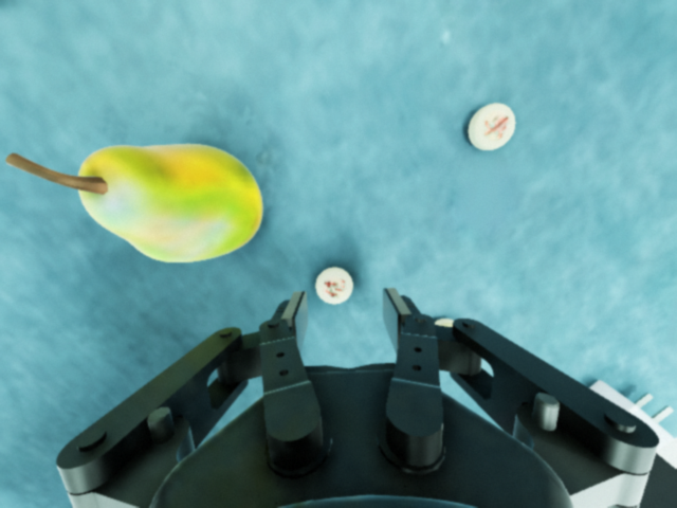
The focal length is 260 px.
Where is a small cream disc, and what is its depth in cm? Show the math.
Location: (339, 284)
Edge pixels: (316, 285), (353, 285)
Span in the image = 353 - 316 = 37 px
Actual span: about 2.6 cm
Depth = focal length * actual span / span in the image = 260 * 2.6 / 37 = 18.3 cm
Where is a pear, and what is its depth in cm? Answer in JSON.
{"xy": [128, 199], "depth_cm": 9.0}
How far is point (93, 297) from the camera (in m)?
0.19
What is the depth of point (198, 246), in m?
0.13
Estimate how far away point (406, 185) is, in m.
0.17
